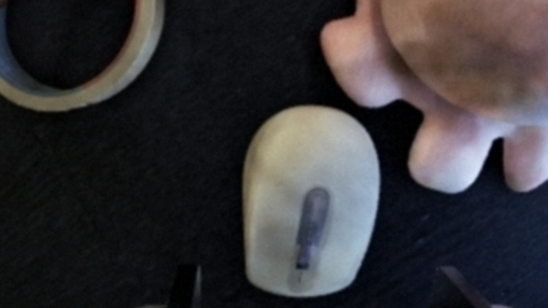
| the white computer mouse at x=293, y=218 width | 6 cm |
